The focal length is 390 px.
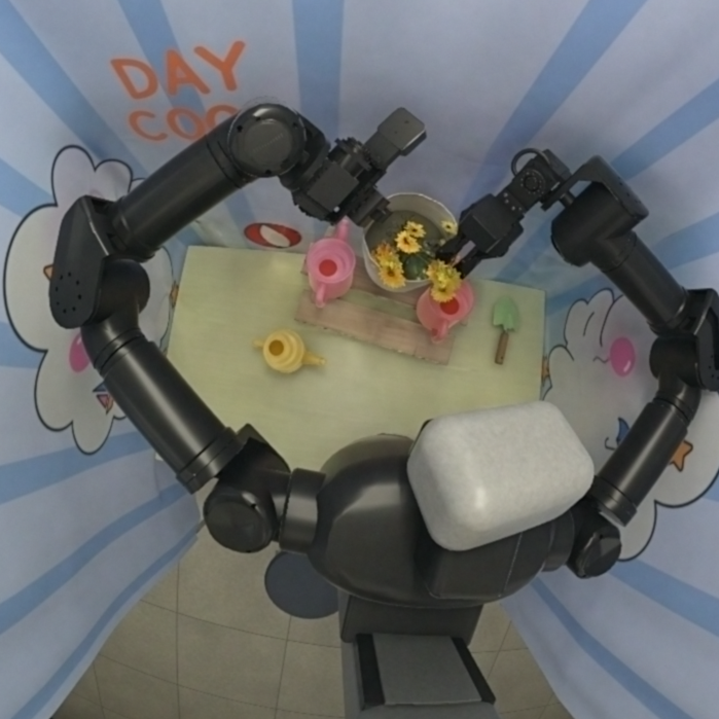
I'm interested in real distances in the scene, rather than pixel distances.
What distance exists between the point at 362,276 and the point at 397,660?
747mm

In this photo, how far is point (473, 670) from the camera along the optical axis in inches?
13.07

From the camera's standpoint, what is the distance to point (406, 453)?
0.43m

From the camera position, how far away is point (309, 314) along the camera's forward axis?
94.4 cm

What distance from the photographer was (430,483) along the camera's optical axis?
11.24 inches

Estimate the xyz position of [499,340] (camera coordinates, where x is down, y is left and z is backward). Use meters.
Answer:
(-0.050, -0.383, -1.009)

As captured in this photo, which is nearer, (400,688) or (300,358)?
(400,688)

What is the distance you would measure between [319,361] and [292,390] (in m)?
0.14

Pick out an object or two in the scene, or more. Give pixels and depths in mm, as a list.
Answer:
- light pink watering can (326, 280): 742 mm
- yellow watering can (294, 353): 867 mm

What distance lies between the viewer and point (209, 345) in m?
0.97

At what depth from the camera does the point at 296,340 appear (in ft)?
2.85

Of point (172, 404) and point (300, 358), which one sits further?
point (300, 358)

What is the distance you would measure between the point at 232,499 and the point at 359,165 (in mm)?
378

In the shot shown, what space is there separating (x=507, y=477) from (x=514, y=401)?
82.4 centimetres

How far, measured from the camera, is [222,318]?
97.4 cm

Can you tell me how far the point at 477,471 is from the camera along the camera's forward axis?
0.26m

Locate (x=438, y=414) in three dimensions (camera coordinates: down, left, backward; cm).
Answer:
(14.4, -20.9, -99.7)

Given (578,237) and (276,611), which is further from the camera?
(276,611)
